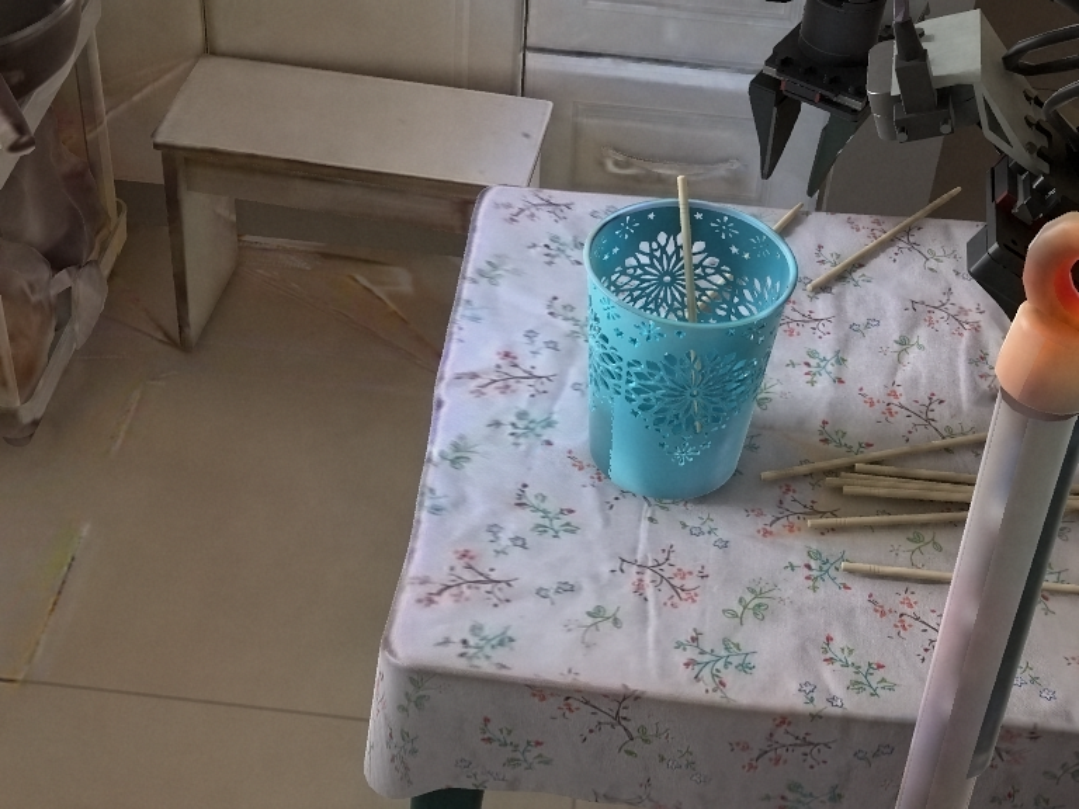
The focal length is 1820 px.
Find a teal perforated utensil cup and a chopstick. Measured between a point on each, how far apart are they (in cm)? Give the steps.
Teal perforated utensil cup: at (659, 405), depth ≈ 111.3 cm
Chopstick: at (774, 475), depth ≈ 119.0 cm
Gap across the image ≈ 9.2 cm
Depth gap = 119.0 - 111.3 = 7.7 cm
Total distance = √(gap across the image² + depth gap²) = √(9.2² + 7.7²) = 12.0 cm
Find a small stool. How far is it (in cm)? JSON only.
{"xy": [342, 145], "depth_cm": 175.0}
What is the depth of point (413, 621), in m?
1.075
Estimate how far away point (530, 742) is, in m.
1.084
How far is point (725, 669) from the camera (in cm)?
106.1
